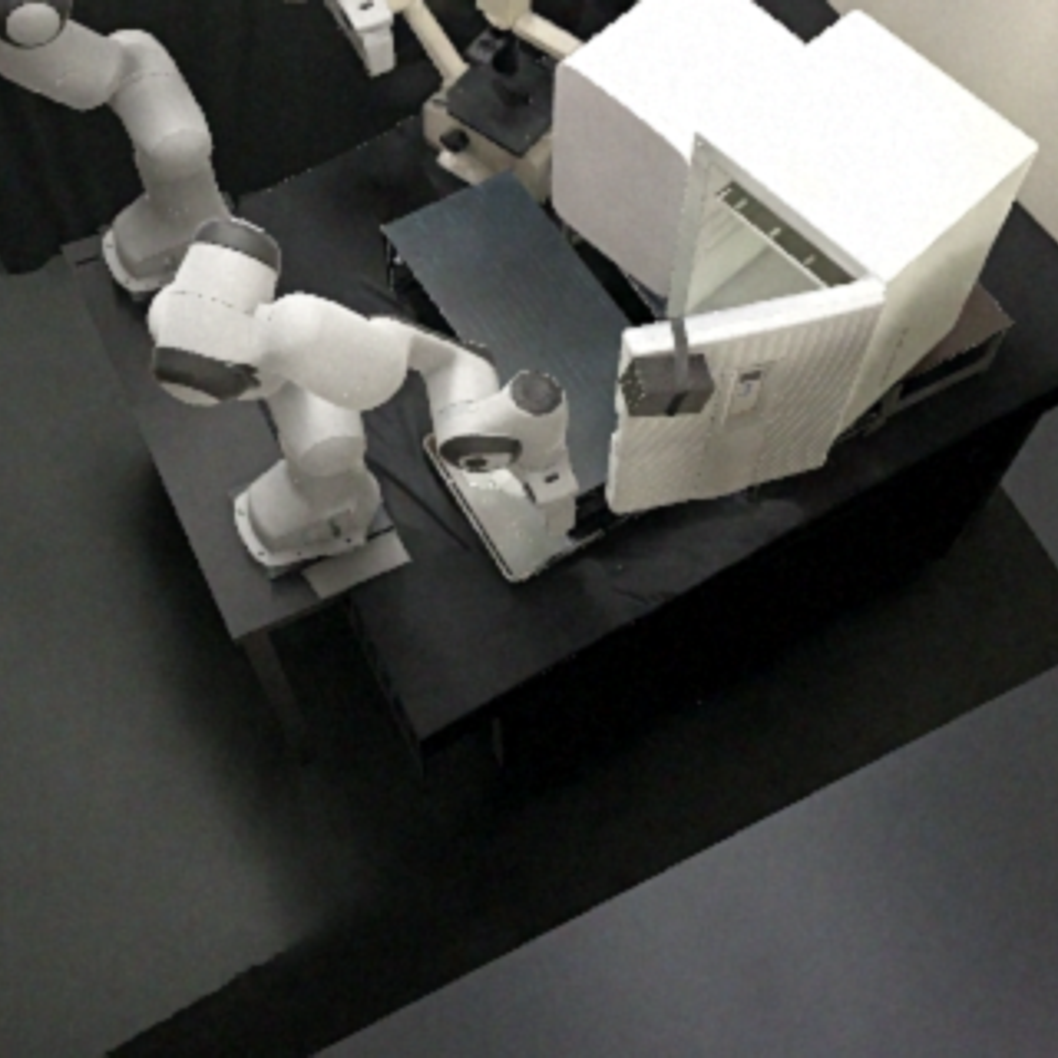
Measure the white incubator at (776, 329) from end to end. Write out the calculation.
True size: about 69.8 cm
Edges: (697, 499), (909, 49)
Apparent size = sqrt((909 - 697)^2 + (499 - 49)^2) = 497 px
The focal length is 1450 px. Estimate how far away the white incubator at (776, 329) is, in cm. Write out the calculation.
Depth = focal length * true size / apparent size = 1450 * 69.8 / 497 = 203.6 cm
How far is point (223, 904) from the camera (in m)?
2.72
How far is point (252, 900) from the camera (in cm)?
273.3
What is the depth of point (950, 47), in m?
2.68
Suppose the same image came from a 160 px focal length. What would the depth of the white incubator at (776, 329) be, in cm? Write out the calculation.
Depth = focal length * true size / apparent size = 160 * 69.8 / 497 = 22.5 cm
